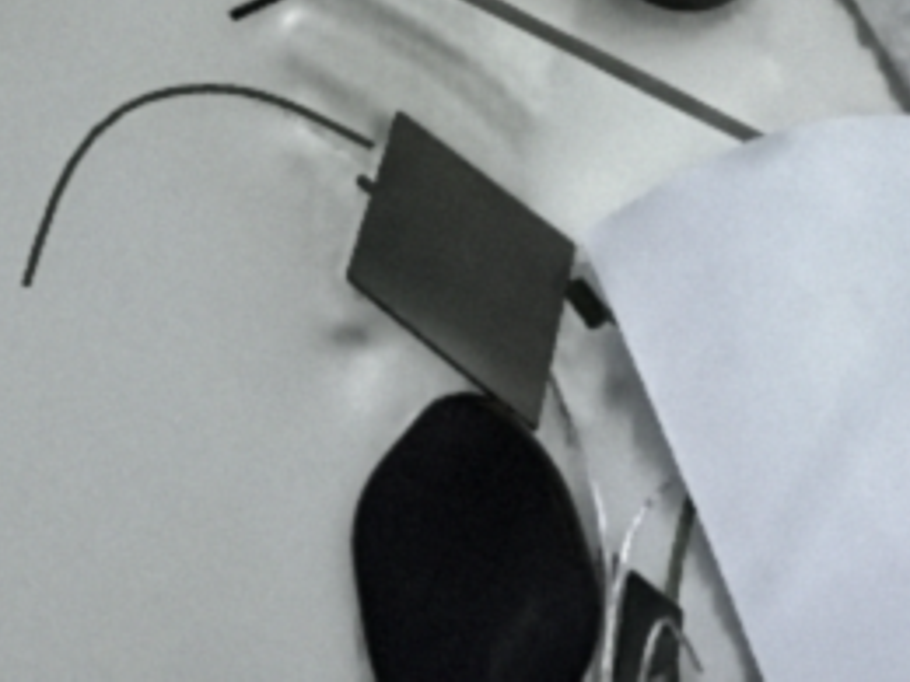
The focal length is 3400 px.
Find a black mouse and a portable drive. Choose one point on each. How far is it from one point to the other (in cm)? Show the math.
Black mouse: pixel (474, 554), depth ≈ 153.5 cm
Portable drive: pixel (481, 306), depth ≈ 162.5 cm
Gap across the image ≈ 10.6 cm
Depth gap = 162.5 − 153.5 = 9.0 cm
Distance = √(gap across the image² + depth gap²) = √(10.6² + 9.0²) = 13.9 cm
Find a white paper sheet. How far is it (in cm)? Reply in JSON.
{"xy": [876, 334], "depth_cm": 161.9}
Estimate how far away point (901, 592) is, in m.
1.561
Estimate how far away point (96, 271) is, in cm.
162.7
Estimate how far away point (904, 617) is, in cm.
155.5
